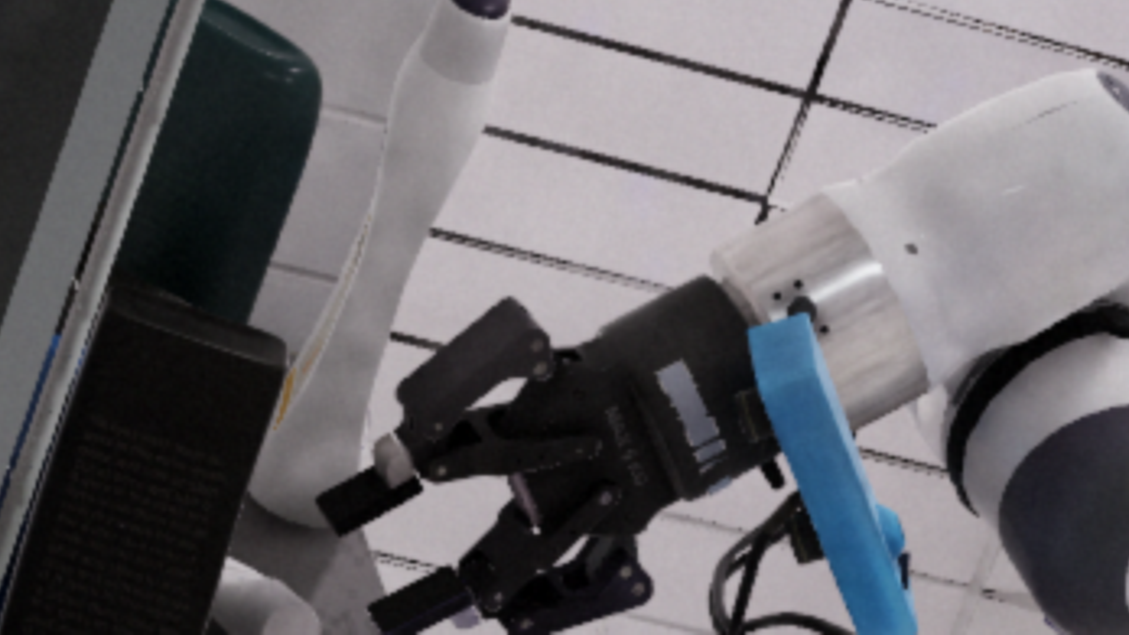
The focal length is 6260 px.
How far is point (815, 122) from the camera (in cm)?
389.4
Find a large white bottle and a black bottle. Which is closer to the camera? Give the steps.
Large white bottle: pixel (307, 434), depth ≈ 246.2 cm
Black bottle: pixel (148, 444), depth ≈ 218.0 cm
Comparison: 218.0 < 246.2
Answer: black bottle
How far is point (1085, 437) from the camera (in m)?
2.368
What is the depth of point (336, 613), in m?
2.421
